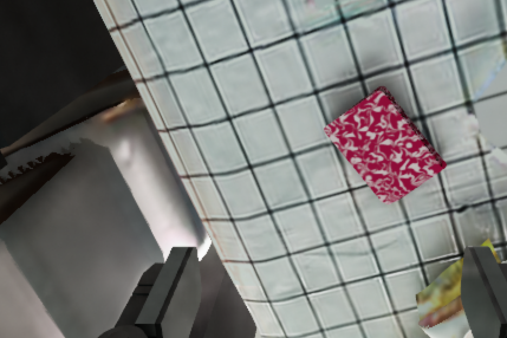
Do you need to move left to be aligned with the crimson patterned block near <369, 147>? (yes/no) no
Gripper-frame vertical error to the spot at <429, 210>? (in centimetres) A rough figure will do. It's 14 cm down.
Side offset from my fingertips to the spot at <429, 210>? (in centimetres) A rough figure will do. My estimate is 9 cm right.
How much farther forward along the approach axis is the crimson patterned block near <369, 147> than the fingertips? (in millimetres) Something like 248 mm.
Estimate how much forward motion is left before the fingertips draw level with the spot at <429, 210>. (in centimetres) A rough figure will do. 27 cm.
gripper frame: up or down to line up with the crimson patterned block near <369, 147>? It's down.
